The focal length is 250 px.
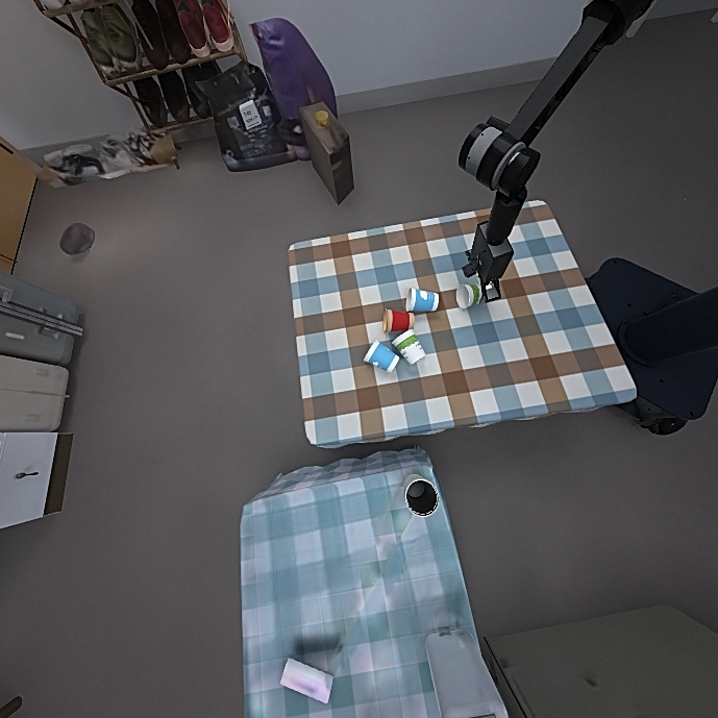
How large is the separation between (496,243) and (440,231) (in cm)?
40.1

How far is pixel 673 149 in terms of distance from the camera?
1387 millimetres

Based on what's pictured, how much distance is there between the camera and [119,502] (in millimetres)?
1094

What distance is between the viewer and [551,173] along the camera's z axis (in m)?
1.40

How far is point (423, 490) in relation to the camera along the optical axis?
2.253ft

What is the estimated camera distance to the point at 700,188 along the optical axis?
1303mm

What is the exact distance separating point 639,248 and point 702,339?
3.051ft

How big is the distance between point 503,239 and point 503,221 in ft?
0.17

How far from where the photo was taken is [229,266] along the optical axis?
138.8cm

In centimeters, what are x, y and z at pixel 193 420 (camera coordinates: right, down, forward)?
(-76.4, 28.1, 116.7)

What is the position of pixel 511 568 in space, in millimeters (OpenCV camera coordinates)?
(579, 792, 916)

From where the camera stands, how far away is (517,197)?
392 mm

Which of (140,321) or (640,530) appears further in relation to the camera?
(140,321)

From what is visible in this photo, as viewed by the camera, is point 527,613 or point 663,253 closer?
point 527,613

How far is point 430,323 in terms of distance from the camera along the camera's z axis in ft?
2.43

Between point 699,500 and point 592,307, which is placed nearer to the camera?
point 592,307

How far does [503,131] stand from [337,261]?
555mm
